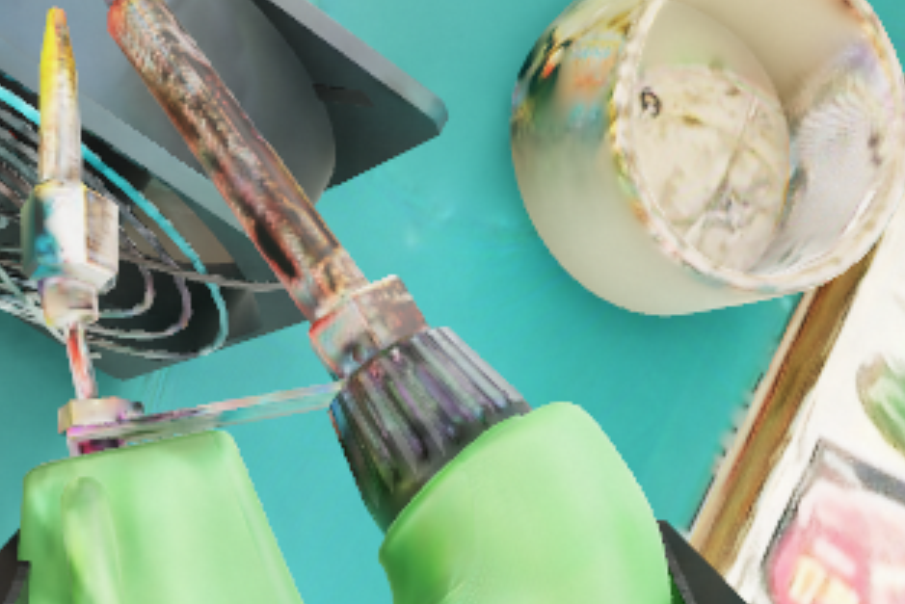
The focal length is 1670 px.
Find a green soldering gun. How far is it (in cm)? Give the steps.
Pixel: (524, 547)
Edges: (23, 487), (658, 528)
Size in the image = √((658 − 23)² + (528 − 487)²) = 636 px
Physical size ≈ 6.4 cm
Depth = focal length × physical size ÷ size in the image = 1670 × 6.4 ÷ 636 = 16.8 cm
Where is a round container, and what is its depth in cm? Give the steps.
Pixel: (761, 128)
Edges: (523, 197), (901, 71)
Size in the image = √((901 − 523)² + (197 − 71)²) = 398 px
Physical size ≈ 9.5 cm
Depth = focal length × physical size ÷ size in the image = 1670 × 9.5 ÷ 398 = 39.9 cm
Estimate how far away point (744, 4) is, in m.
0.416
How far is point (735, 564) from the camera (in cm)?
39.7
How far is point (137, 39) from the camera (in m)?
0.187
